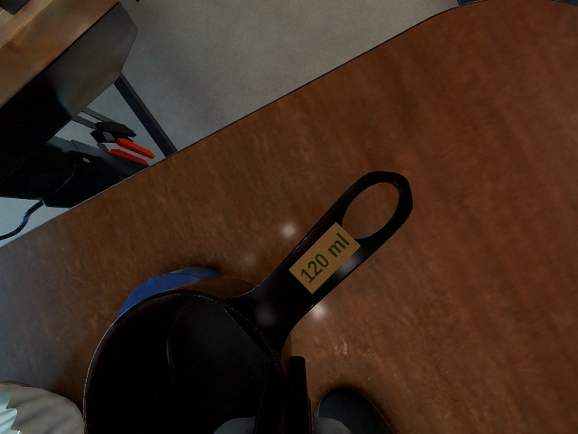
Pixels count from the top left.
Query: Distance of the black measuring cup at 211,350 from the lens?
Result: 4.6 inches
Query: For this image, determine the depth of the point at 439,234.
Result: 6.6 inches
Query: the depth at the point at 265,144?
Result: 7.7 inches
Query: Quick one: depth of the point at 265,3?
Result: 39.6 inches
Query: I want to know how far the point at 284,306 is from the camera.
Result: 2.9 inches
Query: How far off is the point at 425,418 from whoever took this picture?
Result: 6.5 inches
